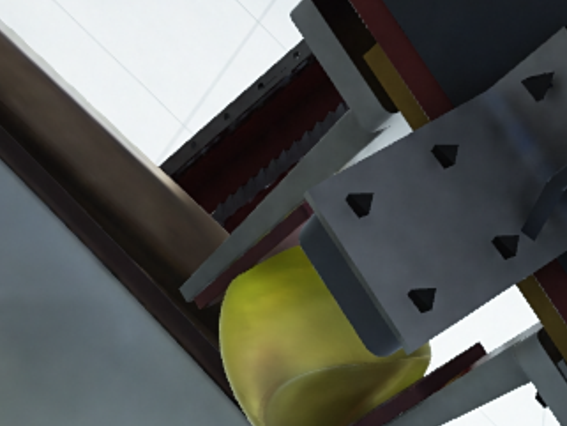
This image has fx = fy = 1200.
Operator: camera to the spot at pixel (483, 60) distance pls
Give it in cm.
Robot: 18.3 cm
Operator: What's the 3D distance the spot at pixel (483, 60) to the spot at pixel (419, 393)? Give it in cm.
Robot: 7.1 cm
Operator: How far does the spot at pixel (437, 297) lie from the point of view of this shot? Give it in cm.
Robot: 16.8 cm
Operator: Along the viewing direction, how far away is the spot at pixel (507, 131)? Give it in cm.
Robot: 18.0 cm
Operator: How far from the camera would you say the spot at pixel (419, 393) is? Give it in cm.
Robot: 22.3 cm
Operator: I'm trying to tell which is farther from the camera, the spot at pixel (136, 290) or the spot at pixel (470, 66).
Robot: the spot at pixel (136, 290)
Operator: does the spot at pixel (393, 359) exceed 10 cm in distance from the camera
Answer yes or no.
Robot: yes
